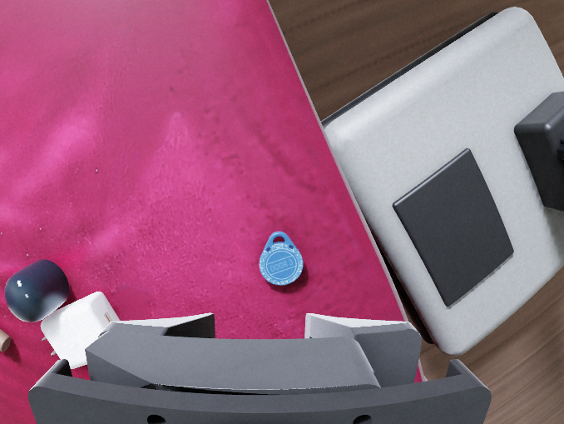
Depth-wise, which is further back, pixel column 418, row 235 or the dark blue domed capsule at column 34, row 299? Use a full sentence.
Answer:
In terms of distance to the camera, between pixel column 418, row 235 and the dark blue domed capsule at column 34, row 299 the larger belongs to pixel column 418, row 235.
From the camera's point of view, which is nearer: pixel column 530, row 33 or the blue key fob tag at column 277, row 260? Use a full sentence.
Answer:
The nearer to the camera, of pixel column 530, row 33 and the blue key fob tag at column 277, row 260, is the blue key fob tag at column 277, row 260.
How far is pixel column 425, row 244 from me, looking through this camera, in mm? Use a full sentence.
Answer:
Pixel column 425, row 244 has a depth from the camera of 491 mm.
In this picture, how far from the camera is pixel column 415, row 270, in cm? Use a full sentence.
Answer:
The distance from the camera to pixel column 415, row 270 is 51.0 cm.
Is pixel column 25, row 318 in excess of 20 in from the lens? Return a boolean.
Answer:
False
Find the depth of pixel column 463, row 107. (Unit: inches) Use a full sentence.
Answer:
Pixel column 463, row 107 has a depth from the camera of 18.4 in.
